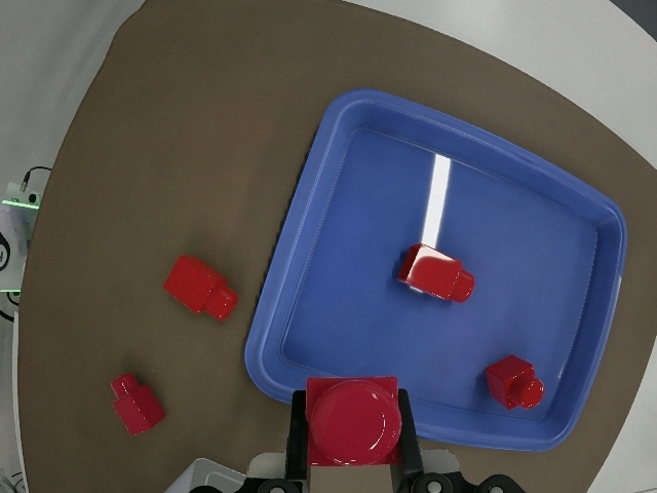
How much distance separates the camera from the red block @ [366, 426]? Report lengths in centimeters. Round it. about 8 centimeters
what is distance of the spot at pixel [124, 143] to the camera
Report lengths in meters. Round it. about 0.28 meters
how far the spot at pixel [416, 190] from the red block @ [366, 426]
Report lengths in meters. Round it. about 0.22 meters
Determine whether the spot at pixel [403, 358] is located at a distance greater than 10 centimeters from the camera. yes
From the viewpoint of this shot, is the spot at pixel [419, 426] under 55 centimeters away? yes
